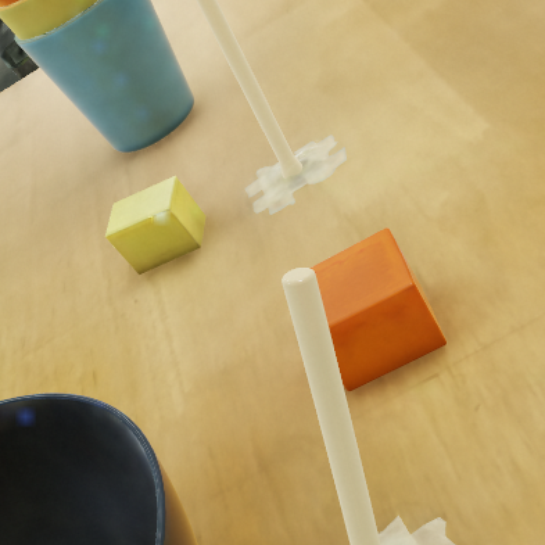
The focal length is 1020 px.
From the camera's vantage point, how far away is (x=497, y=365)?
1.010 feet

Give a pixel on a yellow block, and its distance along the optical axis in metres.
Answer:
(158, 233), 0.457 metres

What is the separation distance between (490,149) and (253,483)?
17.0 centimetres

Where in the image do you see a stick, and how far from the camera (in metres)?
(339,454), 0.232 metres

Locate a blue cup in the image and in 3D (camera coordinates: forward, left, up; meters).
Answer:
[86, 58], at (0.552, 0.098, 0.112)

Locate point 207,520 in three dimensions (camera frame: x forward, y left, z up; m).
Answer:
(0.318, 0.021, -0.079)

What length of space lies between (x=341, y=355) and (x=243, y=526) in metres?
0.062

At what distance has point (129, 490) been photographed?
288 mm

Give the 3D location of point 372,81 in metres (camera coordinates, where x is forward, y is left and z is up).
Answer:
(0.510, -0.049, 0.093)

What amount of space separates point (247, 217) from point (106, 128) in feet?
0.512

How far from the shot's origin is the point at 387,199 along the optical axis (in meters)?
0.416

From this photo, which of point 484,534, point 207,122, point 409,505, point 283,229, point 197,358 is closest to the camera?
point 484,534

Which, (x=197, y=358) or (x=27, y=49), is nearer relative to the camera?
(x=197, y=358)

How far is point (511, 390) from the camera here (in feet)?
0.973

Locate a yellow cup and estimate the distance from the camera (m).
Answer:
(46, 2), 0.533 m

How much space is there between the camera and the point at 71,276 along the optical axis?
0.511 metres

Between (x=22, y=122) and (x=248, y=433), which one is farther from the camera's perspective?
(x=22, y=122)

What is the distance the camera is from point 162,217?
0.450 m

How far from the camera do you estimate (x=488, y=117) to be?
42.6 centimetres

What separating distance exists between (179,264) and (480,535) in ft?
0.773

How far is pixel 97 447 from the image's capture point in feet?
0.948
